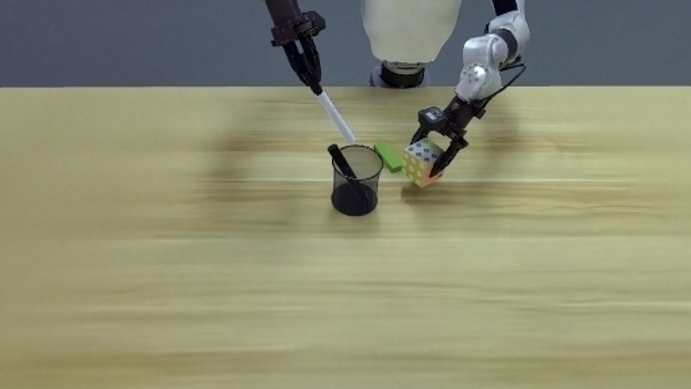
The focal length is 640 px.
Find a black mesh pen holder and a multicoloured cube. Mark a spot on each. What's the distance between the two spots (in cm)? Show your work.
Black mesh pen holder: at (363, 162), depth ≈ 112.7 cm
Multicoloured cube: at (415, 160), depth ≈ 110.3 cm
Difference across the image ≈ 8.8 cm
Depth difference = 112.7 - 110.3 = 2.4 cm
Total distance = √(difference across the image² + depth difference²) = √(8.8² + 2.4²) = 9.1 cm
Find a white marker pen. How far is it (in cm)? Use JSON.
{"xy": [339, 122], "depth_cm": 103.3}
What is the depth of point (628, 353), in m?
0.95
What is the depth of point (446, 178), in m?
1.19
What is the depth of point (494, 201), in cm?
115.8
